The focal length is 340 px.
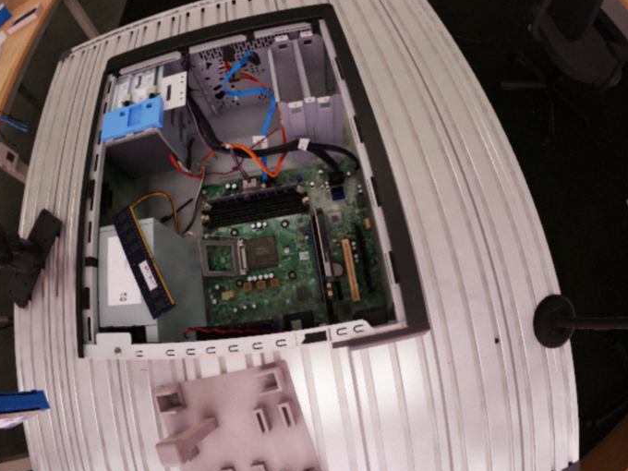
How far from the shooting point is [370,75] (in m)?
0.574

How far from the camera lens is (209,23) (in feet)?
2.091

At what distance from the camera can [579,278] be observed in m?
1.216

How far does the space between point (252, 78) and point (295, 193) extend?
0.177m

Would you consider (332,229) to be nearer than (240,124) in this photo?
Yes

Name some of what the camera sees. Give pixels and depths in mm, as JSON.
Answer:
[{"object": "parts holder tray", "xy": [237, 419], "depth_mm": 422}, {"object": "memory module", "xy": [143, 273], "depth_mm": 321}]

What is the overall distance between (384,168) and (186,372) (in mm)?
391

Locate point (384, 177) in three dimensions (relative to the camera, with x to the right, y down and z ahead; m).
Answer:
(0.070, -0.056, 0.322)

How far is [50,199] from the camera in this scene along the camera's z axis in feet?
1.796

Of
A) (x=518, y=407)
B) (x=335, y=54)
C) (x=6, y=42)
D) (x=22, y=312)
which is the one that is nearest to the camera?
(x=335, y=54)

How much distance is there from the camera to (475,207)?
49.2 centimetres

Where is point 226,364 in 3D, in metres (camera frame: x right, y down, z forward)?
(-0.121, 0.187, 0.448)

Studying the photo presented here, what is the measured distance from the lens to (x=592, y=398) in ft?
3.448

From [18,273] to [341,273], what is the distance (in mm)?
618

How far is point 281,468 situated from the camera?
1.312ft

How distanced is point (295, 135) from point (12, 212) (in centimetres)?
208.5

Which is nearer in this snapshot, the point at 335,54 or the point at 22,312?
the point at 335,54

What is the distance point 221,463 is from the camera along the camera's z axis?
403 mm
